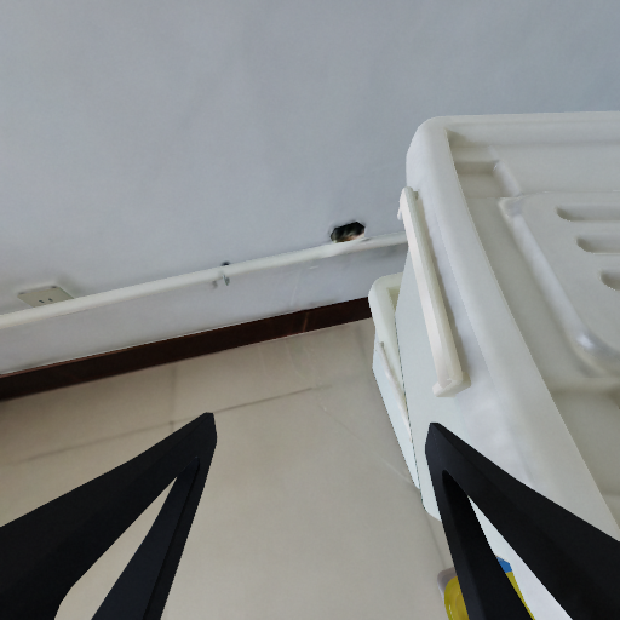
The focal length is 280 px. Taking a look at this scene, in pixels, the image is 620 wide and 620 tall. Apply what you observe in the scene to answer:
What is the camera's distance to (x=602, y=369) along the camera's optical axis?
14.8 cm

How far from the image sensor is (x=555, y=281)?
171 millimetres

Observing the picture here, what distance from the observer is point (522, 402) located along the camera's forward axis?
12.7 cm

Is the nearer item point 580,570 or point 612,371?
point 580,570

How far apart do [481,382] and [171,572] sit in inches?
5.59

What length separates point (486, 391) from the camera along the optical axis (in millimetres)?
134

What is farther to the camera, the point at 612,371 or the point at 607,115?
the point at 607,115

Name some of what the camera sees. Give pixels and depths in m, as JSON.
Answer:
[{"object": "white pipe", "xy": [254, 265], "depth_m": 0.575}, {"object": "white storage box", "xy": [442, 372], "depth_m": 0.147}]

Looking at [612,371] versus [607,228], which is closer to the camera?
[612,371]

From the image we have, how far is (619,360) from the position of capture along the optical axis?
14.4cm

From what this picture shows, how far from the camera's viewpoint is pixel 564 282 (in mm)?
169

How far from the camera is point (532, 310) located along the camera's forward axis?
0.552ft

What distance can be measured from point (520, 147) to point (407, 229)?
0.536 feet

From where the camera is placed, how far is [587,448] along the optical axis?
0.137 metres

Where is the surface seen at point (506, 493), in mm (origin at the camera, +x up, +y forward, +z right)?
(-40, 61, 43)

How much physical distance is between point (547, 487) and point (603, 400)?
78 millimetres

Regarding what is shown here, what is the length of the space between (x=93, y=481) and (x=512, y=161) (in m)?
0.344

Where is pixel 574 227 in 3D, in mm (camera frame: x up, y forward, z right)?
(58, 194, 184)
